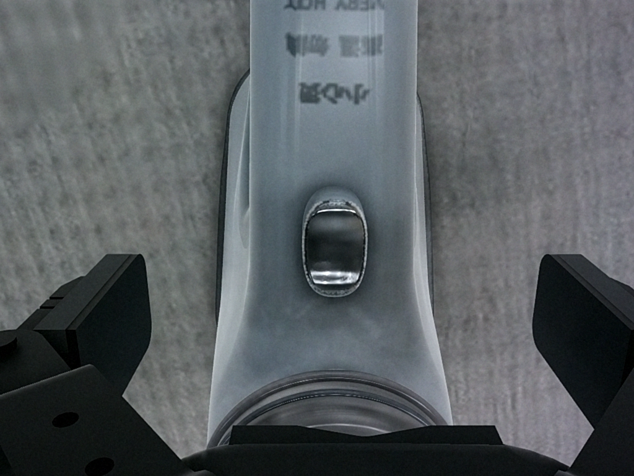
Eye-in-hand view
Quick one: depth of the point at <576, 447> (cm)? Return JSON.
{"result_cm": 23.1}
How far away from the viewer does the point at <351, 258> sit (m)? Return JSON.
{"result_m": 0.107}
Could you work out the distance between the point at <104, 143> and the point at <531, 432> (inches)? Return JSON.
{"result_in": 7.5}
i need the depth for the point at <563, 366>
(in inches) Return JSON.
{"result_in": 4.5}
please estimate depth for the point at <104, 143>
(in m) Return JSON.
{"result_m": 0.191}
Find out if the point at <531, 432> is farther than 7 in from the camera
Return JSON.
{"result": true}
